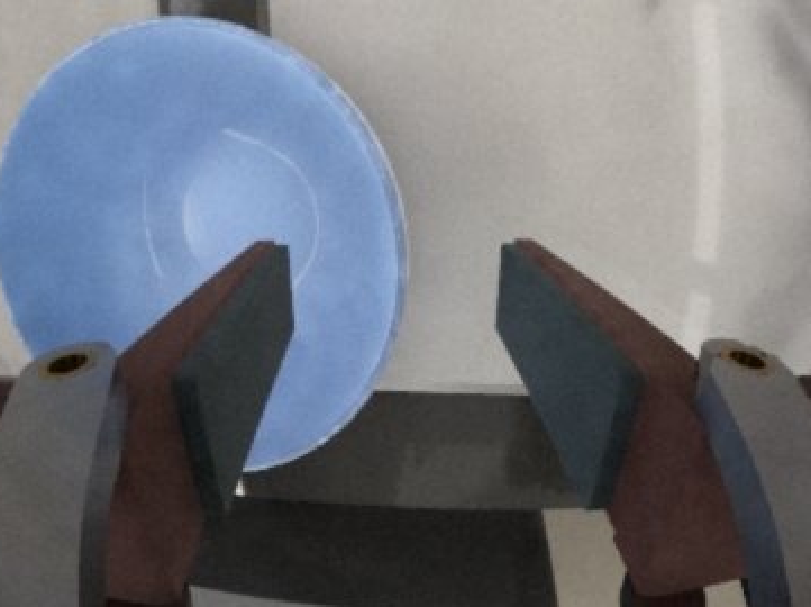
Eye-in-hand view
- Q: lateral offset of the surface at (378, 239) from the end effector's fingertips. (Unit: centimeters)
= left by 0.3
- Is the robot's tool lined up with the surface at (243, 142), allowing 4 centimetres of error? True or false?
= False
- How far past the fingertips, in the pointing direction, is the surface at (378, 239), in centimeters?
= 7.2
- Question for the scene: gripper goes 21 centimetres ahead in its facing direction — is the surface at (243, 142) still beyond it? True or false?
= False
